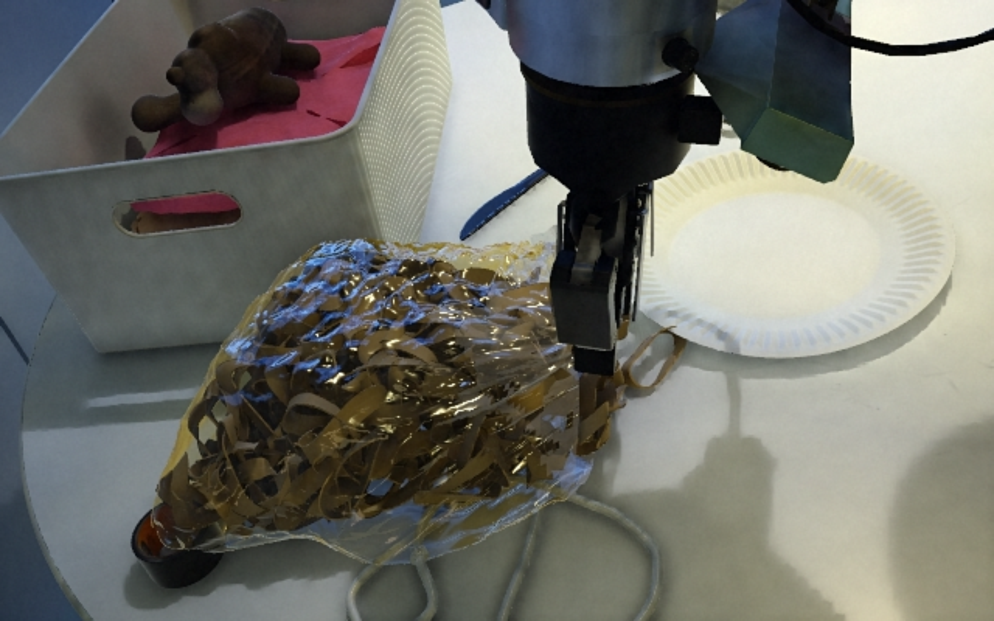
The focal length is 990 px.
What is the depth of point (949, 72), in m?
0.813
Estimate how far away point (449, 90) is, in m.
0.937
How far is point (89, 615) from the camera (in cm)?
55.4
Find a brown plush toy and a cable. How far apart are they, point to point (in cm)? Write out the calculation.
Brown plush toy: pixel (216, 62), depth ≈ 75.9 cm
Cable: pixel (648, 541), depth ≈ 51.6 cm
Difference in the image plane ≈ 42.7 cm
Depth difference = 75.9 - 51.6 = 24.3 cm
Distance = sqrt(difference in the image plane^2 + depth difference^2) = sqrt(42.7^2 + 24.3^2) = 49.1 cm
